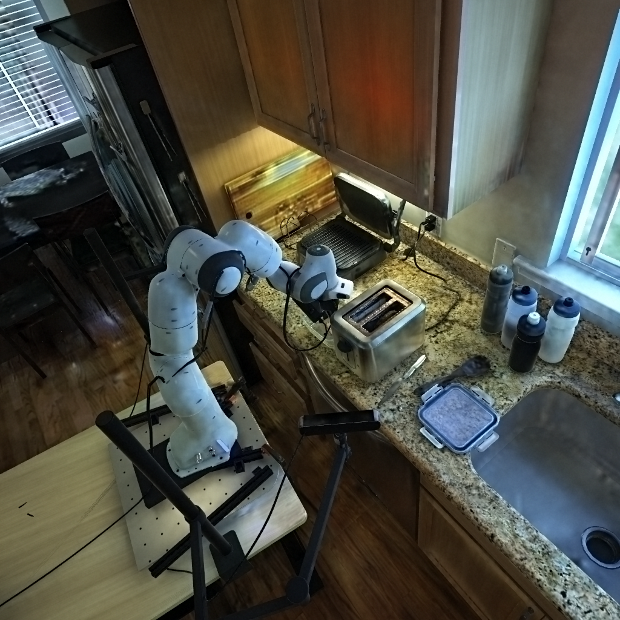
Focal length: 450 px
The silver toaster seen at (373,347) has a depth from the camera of 4.2ft.
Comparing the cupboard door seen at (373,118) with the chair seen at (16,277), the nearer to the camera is the cupboard door.
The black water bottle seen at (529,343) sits 4.1ft from the camera.
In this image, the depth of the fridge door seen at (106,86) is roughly 4.5ft.
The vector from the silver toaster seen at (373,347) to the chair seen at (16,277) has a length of 7.2ft.
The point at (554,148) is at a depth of 3.7ft.
